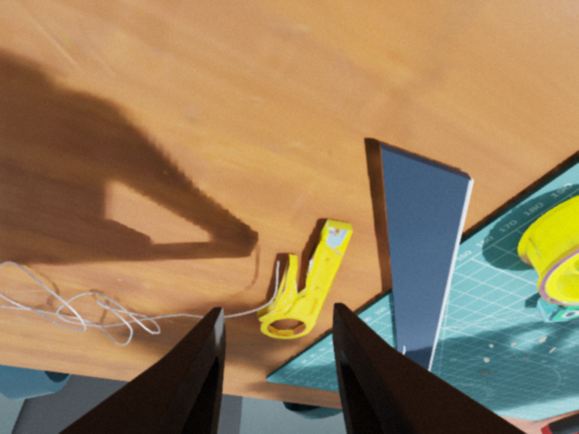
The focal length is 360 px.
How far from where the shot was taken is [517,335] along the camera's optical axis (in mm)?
204

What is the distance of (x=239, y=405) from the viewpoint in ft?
2.411

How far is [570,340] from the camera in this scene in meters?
0.212

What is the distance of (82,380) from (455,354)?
641 millimetres

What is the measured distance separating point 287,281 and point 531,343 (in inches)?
6.47

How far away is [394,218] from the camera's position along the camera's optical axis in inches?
4.79

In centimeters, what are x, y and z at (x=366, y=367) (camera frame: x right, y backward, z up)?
(1.7, -7.8, -3.2)

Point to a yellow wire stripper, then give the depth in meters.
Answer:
(321, 257), 0.138 meters

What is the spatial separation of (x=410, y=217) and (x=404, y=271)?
33 millimetres

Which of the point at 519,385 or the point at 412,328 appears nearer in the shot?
the point at 412,328

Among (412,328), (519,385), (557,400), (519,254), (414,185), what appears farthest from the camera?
(557,400)

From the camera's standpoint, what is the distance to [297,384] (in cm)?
24.9

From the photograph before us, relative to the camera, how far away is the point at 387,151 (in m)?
0.101

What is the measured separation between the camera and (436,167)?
106mm

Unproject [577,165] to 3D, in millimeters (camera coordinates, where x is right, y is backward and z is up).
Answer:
(88, -111, 16)

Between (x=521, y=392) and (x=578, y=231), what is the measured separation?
9.17 inches

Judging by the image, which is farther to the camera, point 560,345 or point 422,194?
point 560,345

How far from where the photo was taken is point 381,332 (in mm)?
193
